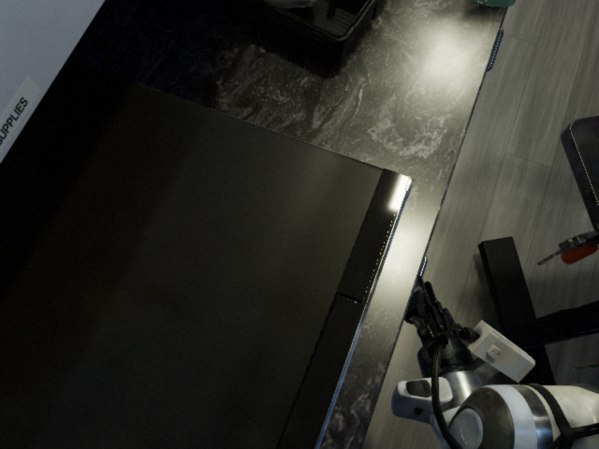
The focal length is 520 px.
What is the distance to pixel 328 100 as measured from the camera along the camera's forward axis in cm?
82.2

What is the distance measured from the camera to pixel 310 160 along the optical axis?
1.340ft

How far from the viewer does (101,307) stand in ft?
1.226

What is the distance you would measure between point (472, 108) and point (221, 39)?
16.55 inches

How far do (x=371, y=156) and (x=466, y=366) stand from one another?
0.327 m

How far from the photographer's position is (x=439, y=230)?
63.51 inches

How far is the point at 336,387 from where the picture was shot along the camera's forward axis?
35.3cm

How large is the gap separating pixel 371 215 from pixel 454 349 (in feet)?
1.328

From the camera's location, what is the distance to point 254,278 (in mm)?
378

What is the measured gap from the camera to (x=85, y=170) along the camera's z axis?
0.409 metres

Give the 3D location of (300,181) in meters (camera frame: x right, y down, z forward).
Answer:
(0.001, -0.034, 0.403)

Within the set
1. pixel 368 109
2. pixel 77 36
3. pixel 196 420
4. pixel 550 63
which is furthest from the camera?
pixel 550 63

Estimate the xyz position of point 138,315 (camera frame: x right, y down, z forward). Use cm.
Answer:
(-11.4, 6.5, 37.1)

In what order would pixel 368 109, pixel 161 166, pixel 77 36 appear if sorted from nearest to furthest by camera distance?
pixel 77 36
pixel 161 166
pixel 368 109

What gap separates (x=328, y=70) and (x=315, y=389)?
0.607m

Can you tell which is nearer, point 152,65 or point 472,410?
point 472,410

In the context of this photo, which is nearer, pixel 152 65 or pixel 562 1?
pixel 152 65

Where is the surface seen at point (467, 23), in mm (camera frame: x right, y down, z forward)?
(278, -333, 865)

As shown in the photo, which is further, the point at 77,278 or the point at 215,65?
the point at 215,65

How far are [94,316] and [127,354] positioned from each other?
0.037m

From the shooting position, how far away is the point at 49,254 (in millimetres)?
387

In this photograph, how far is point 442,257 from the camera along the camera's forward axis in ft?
5.200
